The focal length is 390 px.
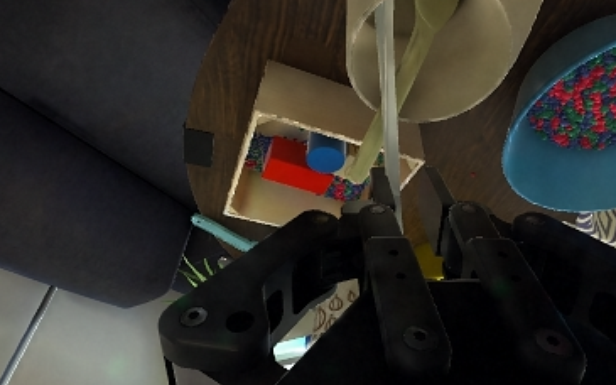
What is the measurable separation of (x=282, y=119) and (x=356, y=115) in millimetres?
62

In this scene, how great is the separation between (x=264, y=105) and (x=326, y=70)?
69 mm

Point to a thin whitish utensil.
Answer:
(390, 142)

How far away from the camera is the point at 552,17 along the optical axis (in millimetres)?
248

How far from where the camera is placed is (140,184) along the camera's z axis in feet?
4.714

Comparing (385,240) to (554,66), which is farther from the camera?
(554,66)

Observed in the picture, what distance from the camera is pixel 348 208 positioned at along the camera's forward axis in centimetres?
13.8

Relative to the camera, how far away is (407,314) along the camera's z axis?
0.079m

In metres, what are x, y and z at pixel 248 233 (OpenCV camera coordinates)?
(-0.067, 0.047, 0.505)

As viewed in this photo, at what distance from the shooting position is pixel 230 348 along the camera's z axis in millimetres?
82

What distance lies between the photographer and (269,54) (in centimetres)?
29.6

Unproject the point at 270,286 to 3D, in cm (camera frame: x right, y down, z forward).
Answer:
(-0.8, 2.3, 10.3)

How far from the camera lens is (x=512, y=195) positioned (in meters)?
0.405

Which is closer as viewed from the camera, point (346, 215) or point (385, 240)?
point (385, 240)

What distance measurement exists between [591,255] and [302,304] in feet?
0.271

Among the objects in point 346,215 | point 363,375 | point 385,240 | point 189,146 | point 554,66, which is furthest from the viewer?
point 189,146

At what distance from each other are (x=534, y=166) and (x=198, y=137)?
300 mm

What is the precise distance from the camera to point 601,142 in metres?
0.310
